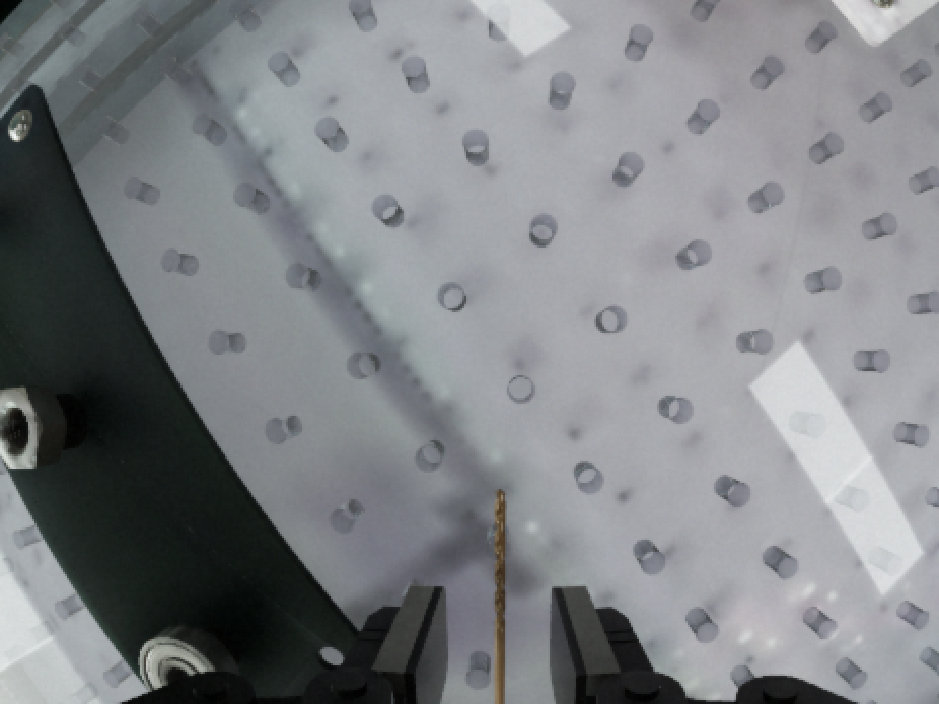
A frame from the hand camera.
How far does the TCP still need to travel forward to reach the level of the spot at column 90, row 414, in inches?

0.6

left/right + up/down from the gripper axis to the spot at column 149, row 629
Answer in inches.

left by 3.6, down by 0.6

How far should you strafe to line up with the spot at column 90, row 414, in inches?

left by 4.1

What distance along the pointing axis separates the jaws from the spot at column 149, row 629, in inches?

0.5

